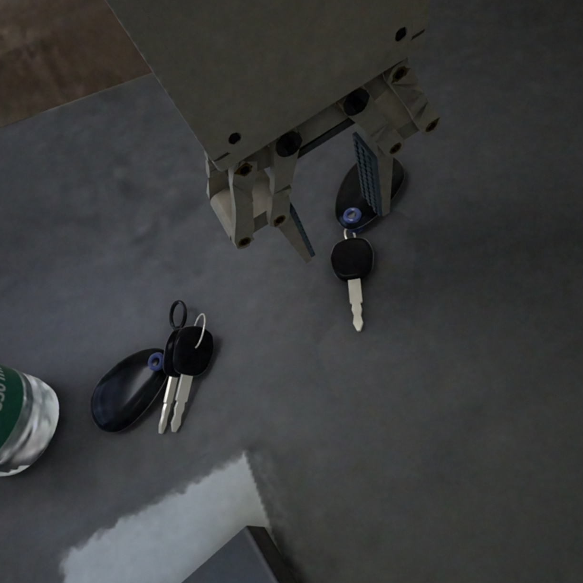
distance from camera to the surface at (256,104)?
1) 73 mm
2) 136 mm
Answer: 2) 136 mm
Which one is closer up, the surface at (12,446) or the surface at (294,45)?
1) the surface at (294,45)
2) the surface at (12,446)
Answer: 1) the surface at (294,45)
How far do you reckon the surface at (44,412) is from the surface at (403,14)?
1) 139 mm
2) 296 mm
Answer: 2) 296 mm
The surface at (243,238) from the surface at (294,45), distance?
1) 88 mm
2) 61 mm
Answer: 1) 88 mm
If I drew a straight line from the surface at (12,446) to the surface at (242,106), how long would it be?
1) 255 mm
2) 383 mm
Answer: 1) 255 mm
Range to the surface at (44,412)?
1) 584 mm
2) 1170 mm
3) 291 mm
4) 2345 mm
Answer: 3) 291 mm
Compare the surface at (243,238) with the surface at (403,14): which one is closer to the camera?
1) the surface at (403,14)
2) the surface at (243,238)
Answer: 1) the surface at (403,14)
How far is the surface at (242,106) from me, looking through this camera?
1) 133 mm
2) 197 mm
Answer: 1) 133 mm
